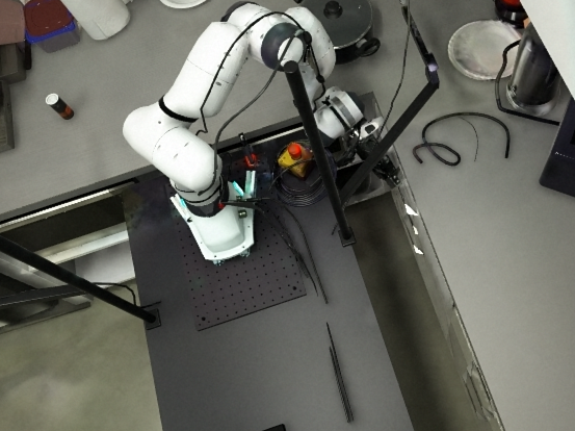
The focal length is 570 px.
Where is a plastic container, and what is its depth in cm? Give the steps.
Pixel: (58, 42)
Opposite edges: (43, 50), (78, 28)
Size in the image = sqrt((78 - 43)**2 + (50 - 28)**2) = 41 px
Actual size ~ 13.8 cm
Depth = focal length * actual size / size in the image = 570 * 13.8 / 41 = 191.9 cm
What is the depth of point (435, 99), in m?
1.771
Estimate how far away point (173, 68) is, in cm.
190.0
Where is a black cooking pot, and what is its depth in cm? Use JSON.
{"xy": [368, 43], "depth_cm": 173.8}
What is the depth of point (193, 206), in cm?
144.6
